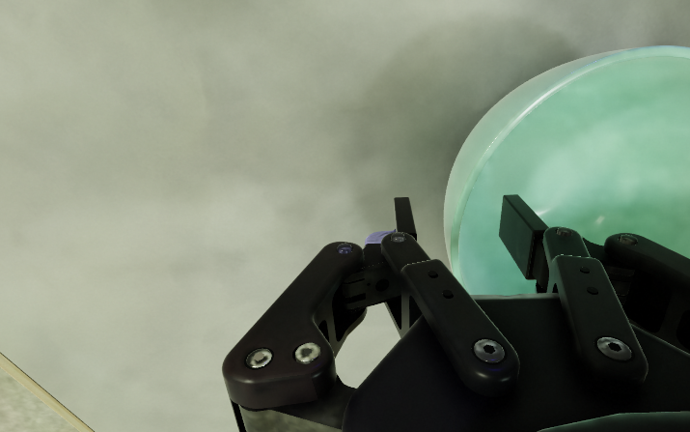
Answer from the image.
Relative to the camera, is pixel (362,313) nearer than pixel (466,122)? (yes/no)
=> yes
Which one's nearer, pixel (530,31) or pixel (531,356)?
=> pixel (531,356)
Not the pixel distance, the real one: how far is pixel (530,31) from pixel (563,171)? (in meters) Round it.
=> about 0.09m
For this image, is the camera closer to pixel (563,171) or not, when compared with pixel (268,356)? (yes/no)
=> no
